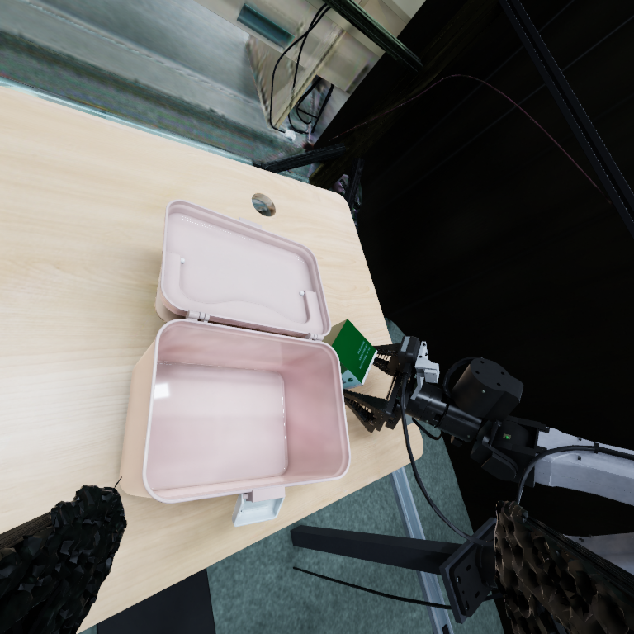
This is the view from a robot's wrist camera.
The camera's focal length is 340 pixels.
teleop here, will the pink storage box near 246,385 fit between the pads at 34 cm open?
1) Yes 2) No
1) Yes
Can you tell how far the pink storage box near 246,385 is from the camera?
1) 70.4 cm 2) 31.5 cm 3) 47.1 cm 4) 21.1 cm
3) 47.1 cm
